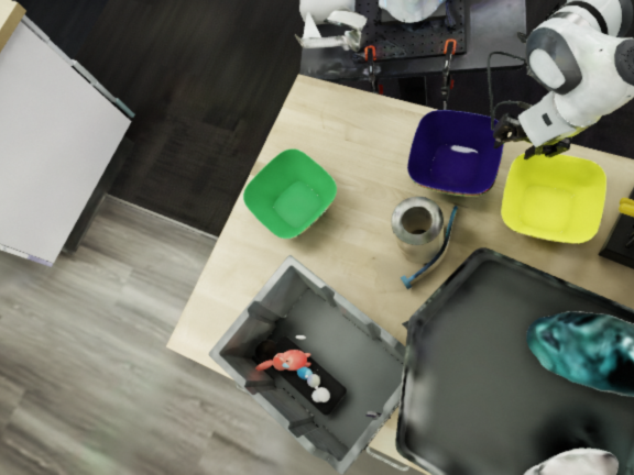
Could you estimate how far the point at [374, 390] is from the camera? The depth is 110.8cm.
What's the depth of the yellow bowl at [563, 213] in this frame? The depth is 114.0cm.
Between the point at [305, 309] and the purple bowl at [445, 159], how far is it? 48.9cm
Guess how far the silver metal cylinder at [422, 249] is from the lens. 106.8cm or so.
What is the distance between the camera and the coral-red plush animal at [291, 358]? Looks like 109.9cm.
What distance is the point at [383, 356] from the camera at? About 112.6cm from the camera.
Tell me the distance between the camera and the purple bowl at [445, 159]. Close to 122.2cm.
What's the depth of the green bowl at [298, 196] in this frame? It's about 130.2cm away.
